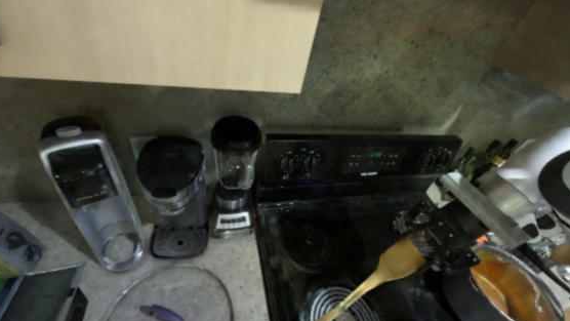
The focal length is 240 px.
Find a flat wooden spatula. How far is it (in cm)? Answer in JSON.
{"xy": [405, 259], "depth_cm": 50.8}
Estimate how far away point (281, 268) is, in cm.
71.9
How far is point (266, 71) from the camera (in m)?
0.355
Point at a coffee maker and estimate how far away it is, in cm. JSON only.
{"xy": [168, 162], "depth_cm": 58.6}
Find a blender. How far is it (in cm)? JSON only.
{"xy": [236, 135], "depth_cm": 62.1}
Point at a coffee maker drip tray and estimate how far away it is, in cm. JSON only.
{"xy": [180, 239], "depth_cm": 75.5}
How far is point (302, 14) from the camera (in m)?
0.315
